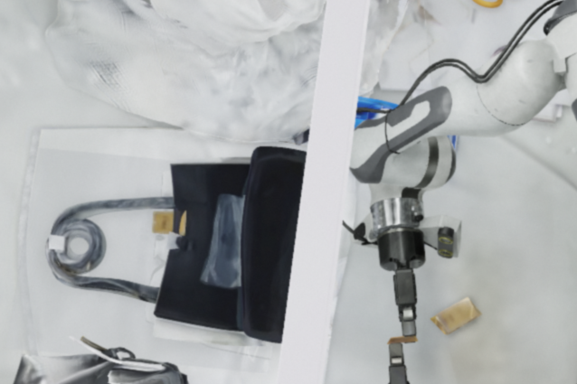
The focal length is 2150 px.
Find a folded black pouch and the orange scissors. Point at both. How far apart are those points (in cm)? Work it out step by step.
Folded black pouch: pixel (223, 213), depth ≈ 375.3 cm
Orange scissors: pixel (488, 4), depth ≈ 389.0 cm
Offset across the image ≈ 60.6 cm
Depth offset = 389.0 − 375.3 = 13.7 cm
Total distance = √(offset across the image² + depth offset²) = √(60.6² + 13.7²) = 62.1 cm
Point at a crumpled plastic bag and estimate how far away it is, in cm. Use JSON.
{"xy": [110, 54], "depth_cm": 385.9}
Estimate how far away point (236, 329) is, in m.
3.683
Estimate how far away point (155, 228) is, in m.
3.768
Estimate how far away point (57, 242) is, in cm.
372.9
